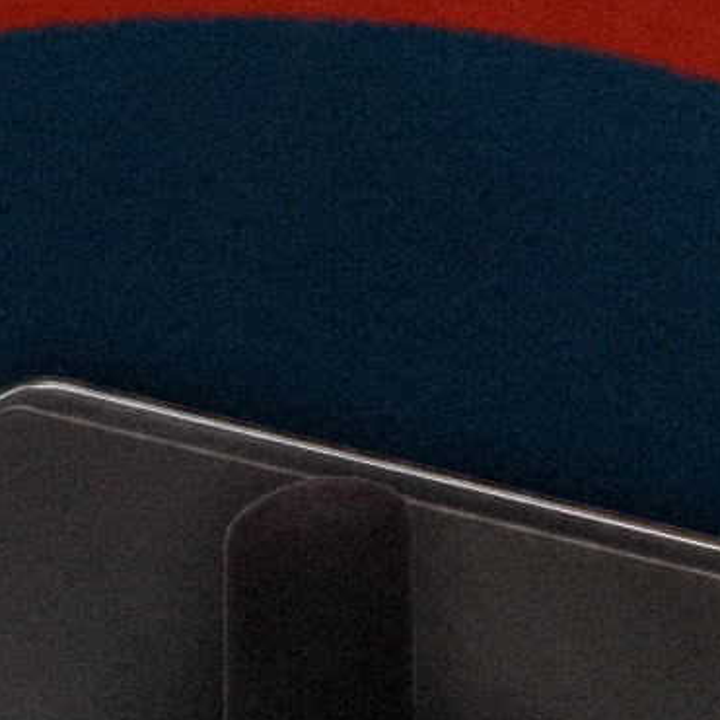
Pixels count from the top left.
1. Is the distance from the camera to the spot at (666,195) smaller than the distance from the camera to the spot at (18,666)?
No.
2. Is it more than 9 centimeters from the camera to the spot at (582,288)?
Yes.
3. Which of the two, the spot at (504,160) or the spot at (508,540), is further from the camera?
The spot at (504,160).
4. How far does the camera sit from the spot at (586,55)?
16.2 centimeters.
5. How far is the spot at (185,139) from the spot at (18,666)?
6.1 centimeters.
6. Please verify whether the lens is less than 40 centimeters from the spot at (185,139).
Yes.
